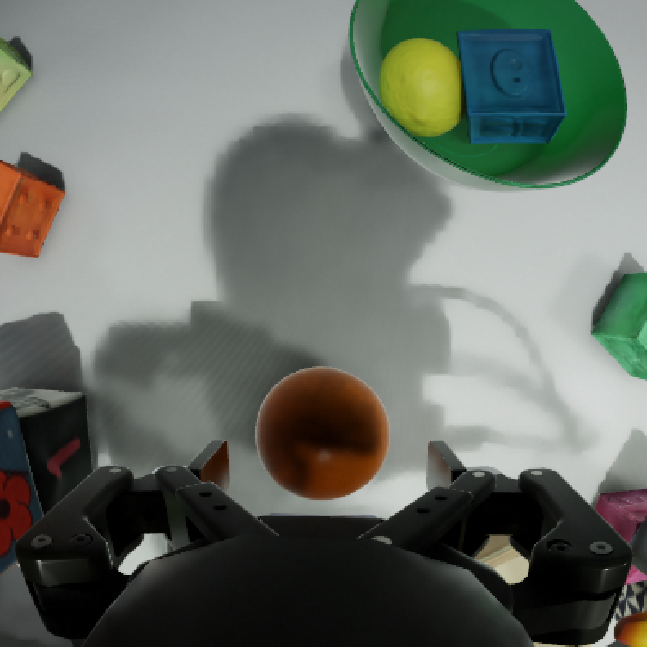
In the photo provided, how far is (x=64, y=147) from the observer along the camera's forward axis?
253 millimetres

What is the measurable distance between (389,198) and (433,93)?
74 mm

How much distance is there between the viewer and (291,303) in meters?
0.25

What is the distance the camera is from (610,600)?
60 millimetres

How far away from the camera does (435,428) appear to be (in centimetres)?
25.0

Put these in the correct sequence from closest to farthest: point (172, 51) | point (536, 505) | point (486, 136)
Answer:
1. point (536, 505)
2. point (486, 136)
3. point (172, 51)

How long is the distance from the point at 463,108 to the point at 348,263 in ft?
0.38

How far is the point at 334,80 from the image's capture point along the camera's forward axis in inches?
9.59

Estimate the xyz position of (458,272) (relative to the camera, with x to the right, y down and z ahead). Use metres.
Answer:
(0.084, -0.032, 0.246)

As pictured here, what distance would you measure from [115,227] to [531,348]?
290 millimetres

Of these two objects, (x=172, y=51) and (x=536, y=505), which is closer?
(x=536, y=505)

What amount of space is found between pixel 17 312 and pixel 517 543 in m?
0.34

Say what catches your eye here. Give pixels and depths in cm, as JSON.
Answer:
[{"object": "orange fruit", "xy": [307, 458], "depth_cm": 18.1}, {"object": "orange block", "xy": [17, 205], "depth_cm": 21.3}]

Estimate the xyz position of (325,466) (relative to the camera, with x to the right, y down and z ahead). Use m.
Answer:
(0.001, 0.065, 0.181)

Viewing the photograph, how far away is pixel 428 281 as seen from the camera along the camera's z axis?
0.809ft

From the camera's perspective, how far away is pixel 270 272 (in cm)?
25.0

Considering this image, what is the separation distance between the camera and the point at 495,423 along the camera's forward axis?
0.25 m
